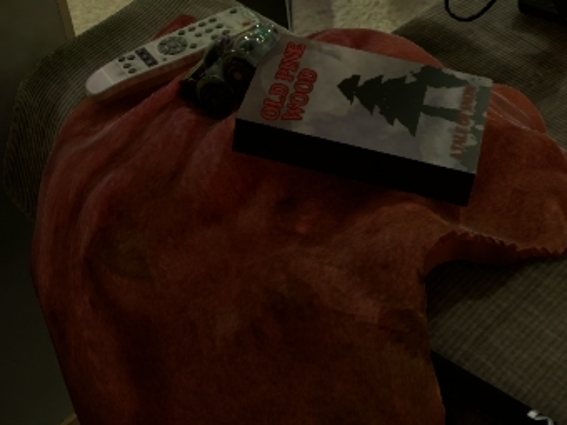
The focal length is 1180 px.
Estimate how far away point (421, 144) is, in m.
0.828
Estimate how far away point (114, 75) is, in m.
1.011
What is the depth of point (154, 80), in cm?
101.2
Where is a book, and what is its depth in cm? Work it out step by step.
Pixel: (361, 97)
Endpoints: (248, 87), (481, 143)
Size in the image = sqrt((481 - 248)^2 + (143 - 87)^2) = 240 px
Actual size: about 17.1 cm
Depth = focal length * actual size / size in the image = 1180 * 17.1 / 240 = 84.1 cm
